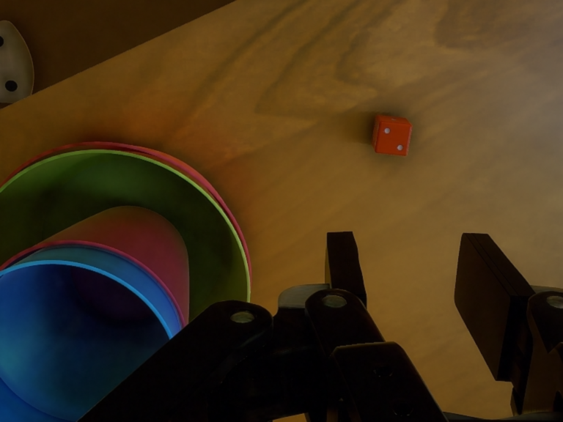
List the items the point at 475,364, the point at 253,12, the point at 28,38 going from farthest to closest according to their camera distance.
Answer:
the point at 28,38 → the point at 475,364 → the point at 253,12

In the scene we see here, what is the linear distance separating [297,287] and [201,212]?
164 mm

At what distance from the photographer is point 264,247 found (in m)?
0.322

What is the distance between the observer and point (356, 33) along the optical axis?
0.931 ft

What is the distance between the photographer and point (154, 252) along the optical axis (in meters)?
0.237

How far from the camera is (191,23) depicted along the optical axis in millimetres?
283

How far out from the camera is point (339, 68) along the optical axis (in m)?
0.289

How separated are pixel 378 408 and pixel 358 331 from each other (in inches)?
1.05

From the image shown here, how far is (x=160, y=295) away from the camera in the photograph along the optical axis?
21.5 centimetres

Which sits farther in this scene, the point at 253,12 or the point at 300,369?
the point at 253,12

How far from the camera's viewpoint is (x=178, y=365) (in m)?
0.104

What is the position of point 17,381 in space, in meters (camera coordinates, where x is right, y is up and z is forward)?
(-0.100, -0.064, 0.237)

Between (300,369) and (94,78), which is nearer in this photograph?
(300,369)

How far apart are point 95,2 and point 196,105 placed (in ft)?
0.805

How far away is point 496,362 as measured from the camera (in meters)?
0.139

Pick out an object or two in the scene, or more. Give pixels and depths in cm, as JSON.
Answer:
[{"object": "red die", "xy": [392, 141], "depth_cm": 28.5}]

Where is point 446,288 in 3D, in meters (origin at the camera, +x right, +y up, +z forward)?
(0.086, -0.041, 0.329)

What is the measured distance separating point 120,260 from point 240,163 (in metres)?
0.106
